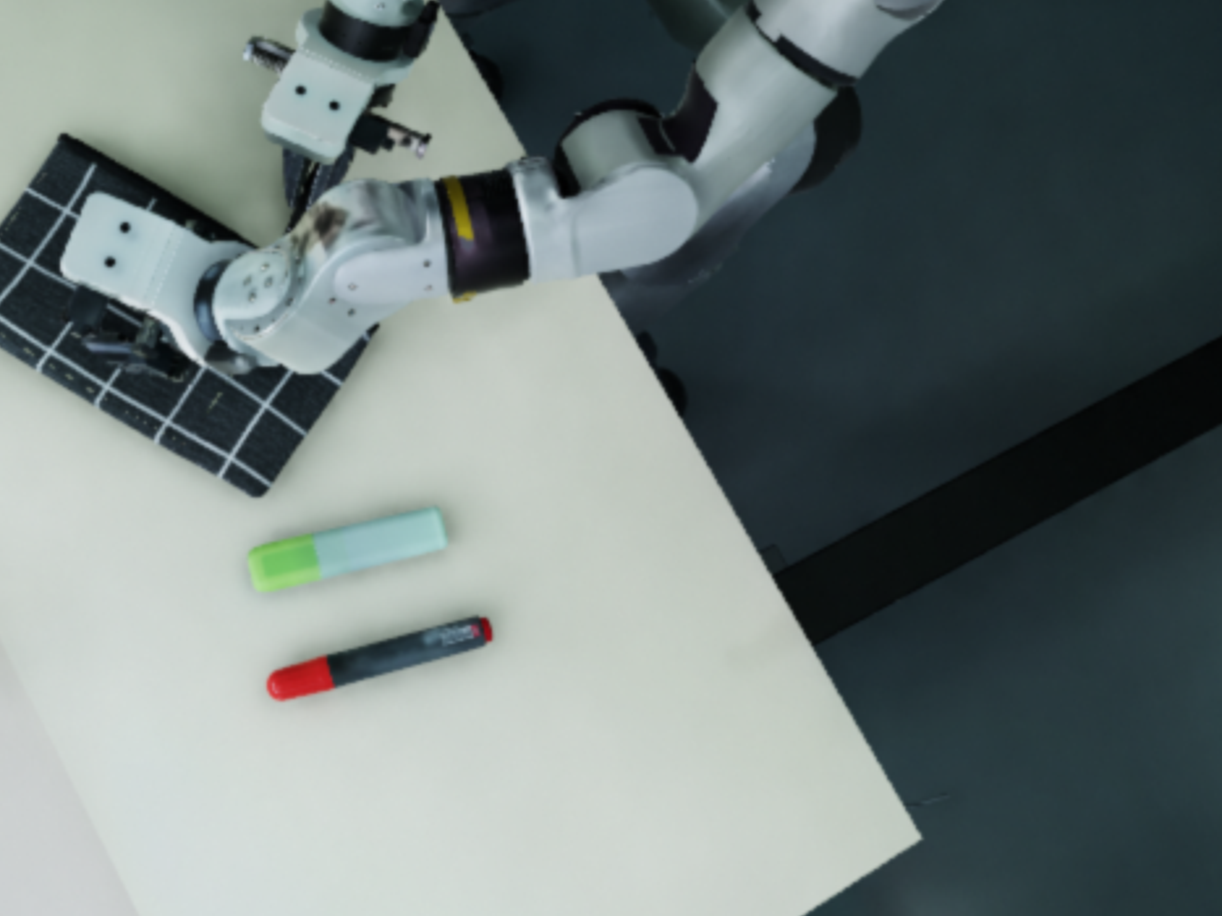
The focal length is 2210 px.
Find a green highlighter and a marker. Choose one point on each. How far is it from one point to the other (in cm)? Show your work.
Green highlighter: at (357, 543), depth: about 124.8 cm
Marker: at (433, 639), depth: about 123.7 cm
Difference in the image plane: about 6.9 cm
Depth difference = 124.8 - 123.7 = 1.1 cm
Distance = sqrt(difference in the image plane^2 + depth difference^2) = sqrt(6.9^2 + 1.1^2) = 7.0 cm
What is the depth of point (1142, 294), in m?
2.210
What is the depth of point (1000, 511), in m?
2.031
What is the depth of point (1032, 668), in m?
2.102
